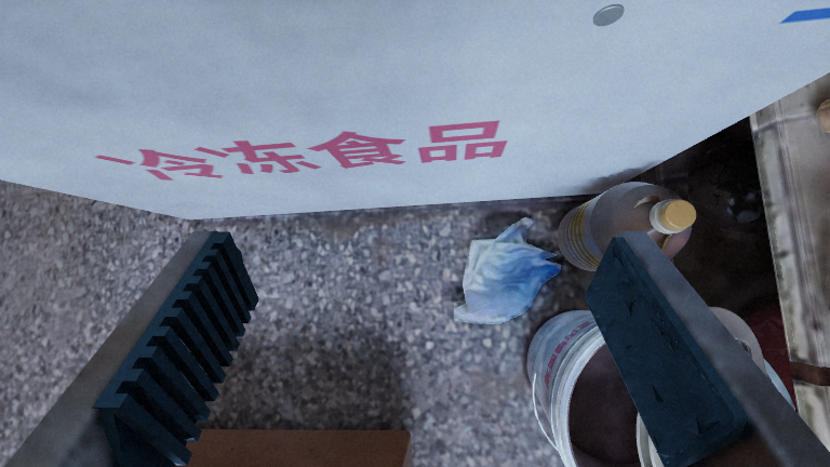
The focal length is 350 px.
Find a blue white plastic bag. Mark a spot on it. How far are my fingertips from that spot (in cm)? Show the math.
Where the fingertips would meet: pixel (419, 268), depth: about 9.0 cm
Blue white plastic bag: pixel (493, 297), depth: about 83.4 cm
Forward = object depth - fingertip depth = 83.4 - 9.0 = 74.4 cm
Right of the fingertips: about 18.3 cm
Down from the fingertips: about 14.3 cm
Total distance = sqrt(forward^2 + right^2 + down^2) = sqrt(74.4^2 + 18.3^2 + 14.3^2) = 77.9 cm
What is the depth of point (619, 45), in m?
0.277
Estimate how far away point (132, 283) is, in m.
0.966
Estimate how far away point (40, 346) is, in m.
0.972
